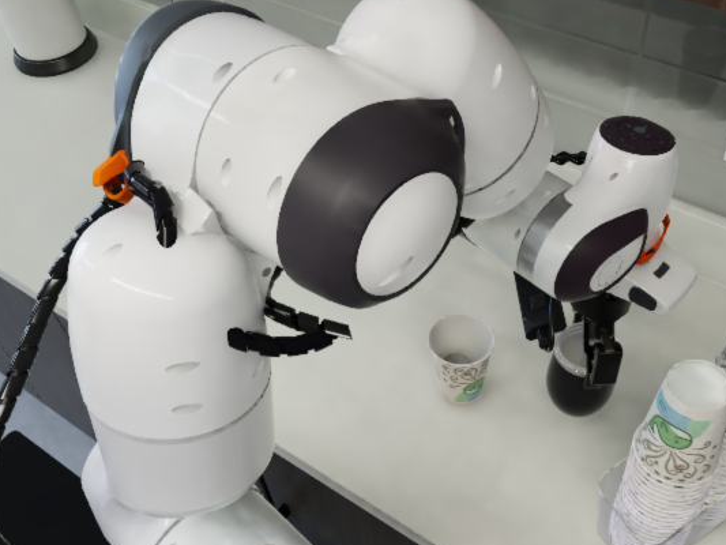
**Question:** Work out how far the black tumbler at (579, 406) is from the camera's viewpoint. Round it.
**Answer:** 103 cm

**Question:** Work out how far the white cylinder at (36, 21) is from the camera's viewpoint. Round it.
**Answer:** 163 cm

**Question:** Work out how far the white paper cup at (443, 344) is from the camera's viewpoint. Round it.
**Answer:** 112 cm

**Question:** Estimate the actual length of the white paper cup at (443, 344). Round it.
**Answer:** 13 cm

